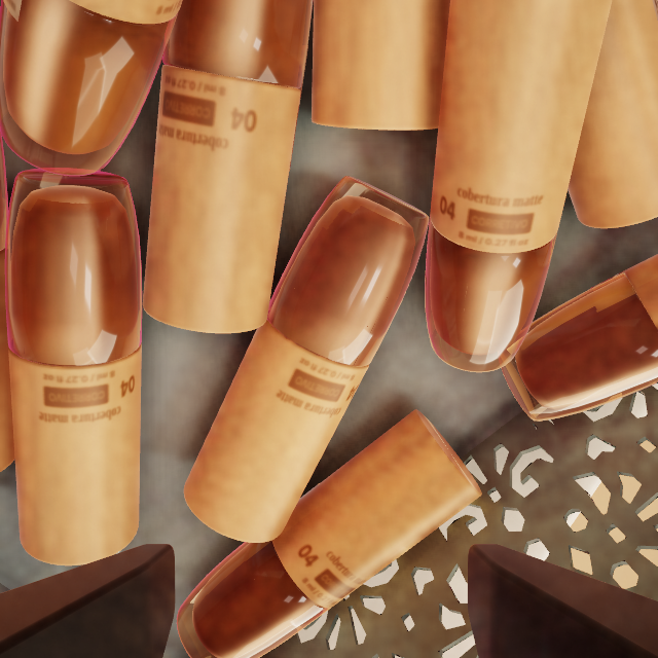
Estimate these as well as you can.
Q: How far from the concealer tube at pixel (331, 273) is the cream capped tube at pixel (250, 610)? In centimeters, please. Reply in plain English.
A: A straight line from the cream capped tube at pixel (250, 610) to the concealer tube at pixel (331, 273) would be 9.0 cm long.
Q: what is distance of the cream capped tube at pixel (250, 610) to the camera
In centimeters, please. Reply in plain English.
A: The range from the camera to the cream capped tube at pixel (250, 610) is 17.0 cm.
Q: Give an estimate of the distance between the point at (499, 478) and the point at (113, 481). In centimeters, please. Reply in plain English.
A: The distance separating the point at (499, 478) and the point at (113, 481) is roughly 9.7 cm.
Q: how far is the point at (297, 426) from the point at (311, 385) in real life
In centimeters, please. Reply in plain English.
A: The point at (311, 385) and the point at (297, 426) sit about 1.0 cm from each other.
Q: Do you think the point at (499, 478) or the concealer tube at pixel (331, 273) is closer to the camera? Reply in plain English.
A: Between the point at (499, 478) and the concealer tube at pixel (331, 273), the one that comes first in depth is the concealer tube at pixel (331, 273).
